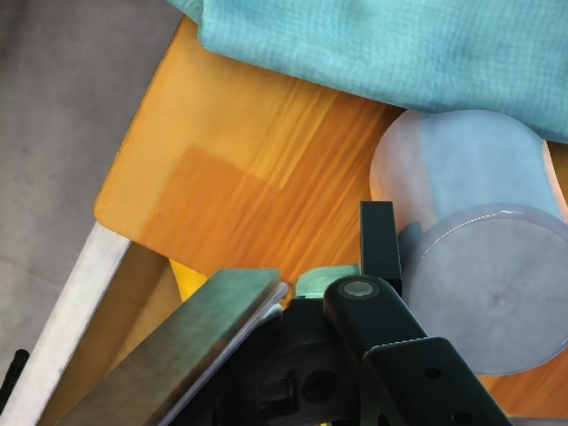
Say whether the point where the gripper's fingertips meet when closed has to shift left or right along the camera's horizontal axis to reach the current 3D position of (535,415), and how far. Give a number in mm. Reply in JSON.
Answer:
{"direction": "right", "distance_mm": 38}

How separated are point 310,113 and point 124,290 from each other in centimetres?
15.6

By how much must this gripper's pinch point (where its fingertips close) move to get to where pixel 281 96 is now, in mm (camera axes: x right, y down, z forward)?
(-45, -37, 40)

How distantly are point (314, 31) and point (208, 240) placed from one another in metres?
0.07

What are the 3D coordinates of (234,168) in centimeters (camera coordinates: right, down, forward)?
(-1.4, -1.3, 21.9)

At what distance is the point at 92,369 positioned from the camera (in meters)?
0.35

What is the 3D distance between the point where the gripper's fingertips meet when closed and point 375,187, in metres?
0.04

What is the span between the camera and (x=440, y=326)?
0.15 metres

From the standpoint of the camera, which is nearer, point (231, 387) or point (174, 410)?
point (174, 410)

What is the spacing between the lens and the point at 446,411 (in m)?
0.09

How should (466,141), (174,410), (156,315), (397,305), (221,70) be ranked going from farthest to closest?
(156,315)
(221,70)
(466,141)
(397,305)
(174,410)

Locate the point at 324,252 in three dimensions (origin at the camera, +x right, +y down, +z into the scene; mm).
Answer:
(12, 12, 228)

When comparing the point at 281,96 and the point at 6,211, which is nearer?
the point at 281,96

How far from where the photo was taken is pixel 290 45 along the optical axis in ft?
0.60

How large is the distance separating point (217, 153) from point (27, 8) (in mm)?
631

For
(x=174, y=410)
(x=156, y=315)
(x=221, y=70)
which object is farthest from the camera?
(x=156, y=315)

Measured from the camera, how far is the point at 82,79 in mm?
799

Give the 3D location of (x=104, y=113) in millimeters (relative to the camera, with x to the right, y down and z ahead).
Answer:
(-188, -105, 813)

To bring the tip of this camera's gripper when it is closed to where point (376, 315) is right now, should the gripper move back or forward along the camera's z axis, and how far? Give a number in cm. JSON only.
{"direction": "back", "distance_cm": 5.3}

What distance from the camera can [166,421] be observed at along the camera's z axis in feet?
0.31

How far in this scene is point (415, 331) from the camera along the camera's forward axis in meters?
0.11

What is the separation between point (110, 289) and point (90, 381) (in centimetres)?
5.0

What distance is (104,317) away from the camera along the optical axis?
0.34 m

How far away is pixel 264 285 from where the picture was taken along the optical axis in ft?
0.39

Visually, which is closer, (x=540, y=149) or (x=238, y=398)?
(x=238, y=398)

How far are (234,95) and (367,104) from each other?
0.04m

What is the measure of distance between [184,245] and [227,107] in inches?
1.77
